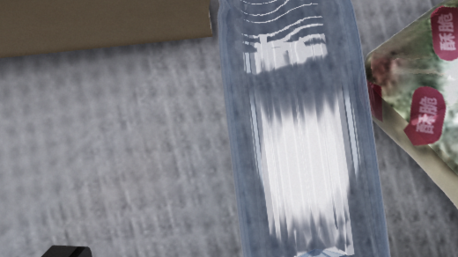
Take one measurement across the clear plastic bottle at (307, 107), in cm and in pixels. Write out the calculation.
True span ≈ 5.3 cm
Opposite edges: (226, 118), (369, 100)
Apparent span = sqrt((369 - 226)^2 + (118 - 100)^2) = 144 px
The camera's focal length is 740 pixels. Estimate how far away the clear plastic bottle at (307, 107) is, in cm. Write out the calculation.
Depth = focal length * true span / apparent span = 740 * 5.3 / 144 = 27.2 cm
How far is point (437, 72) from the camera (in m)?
0.30
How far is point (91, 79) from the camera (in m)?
0.31
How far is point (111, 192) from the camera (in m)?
0.31
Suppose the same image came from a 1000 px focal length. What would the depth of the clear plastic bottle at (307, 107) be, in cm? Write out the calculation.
Depth = focal length * true span / apparent span = 1000 * 5.3 / 144 = 36.8 cm
